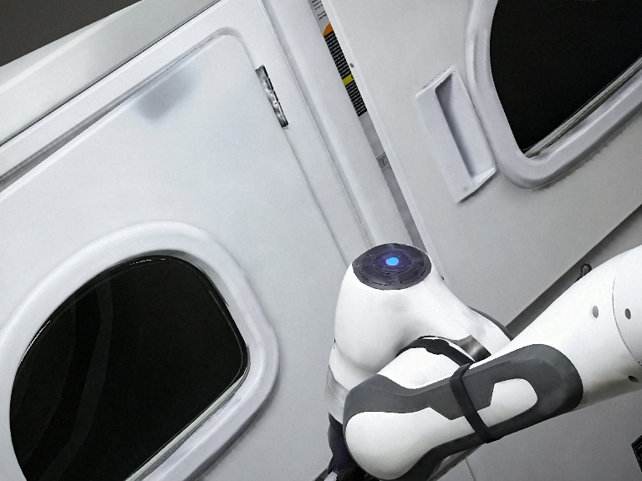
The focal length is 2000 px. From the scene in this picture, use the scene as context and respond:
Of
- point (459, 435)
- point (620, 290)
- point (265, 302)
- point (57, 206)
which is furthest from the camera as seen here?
point (265, 302)

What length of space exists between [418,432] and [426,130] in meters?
0.556

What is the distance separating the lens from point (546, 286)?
7.415 ft

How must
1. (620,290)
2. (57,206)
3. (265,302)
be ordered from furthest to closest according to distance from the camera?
1. (265,302)
2. (57,206)
3. (620,290)

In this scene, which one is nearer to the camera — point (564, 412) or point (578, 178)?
point (564, 412)

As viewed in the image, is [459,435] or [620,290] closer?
[620,290]

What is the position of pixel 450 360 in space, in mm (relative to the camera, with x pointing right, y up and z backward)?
(111, -102, -1698)

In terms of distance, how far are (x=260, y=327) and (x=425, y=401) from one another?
16.85 inches

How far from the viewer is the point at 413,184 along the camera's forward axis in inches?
83.31

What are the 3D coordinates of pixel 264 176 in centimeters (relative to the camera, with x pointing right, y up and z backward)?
(-5.7, 6.5, -203.0)

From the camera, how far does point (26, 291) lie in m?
1.847

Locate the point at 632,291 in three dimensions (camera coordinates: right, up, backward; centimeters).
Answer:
(23.4, -3.8, -150.1)

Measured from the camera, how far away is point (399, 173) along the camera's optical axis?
6.914ft

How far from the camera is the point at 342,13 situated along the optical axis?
2.034 meters

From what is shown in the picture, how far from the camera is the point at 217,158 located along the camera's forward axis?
6.524 ft

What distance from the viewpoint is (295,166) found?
2057mm

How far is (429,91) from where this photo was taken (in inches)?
83.29

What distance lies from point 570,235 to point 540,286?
0.238 ft

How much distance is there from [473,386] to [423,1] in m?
0.634

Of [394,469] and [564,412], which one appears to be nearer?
[564,412]

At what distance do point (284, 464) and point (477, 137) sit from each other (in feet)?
1.363

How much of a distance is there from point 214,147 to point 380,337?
341 millimetres

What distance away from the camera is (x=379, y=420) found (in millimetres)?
1658
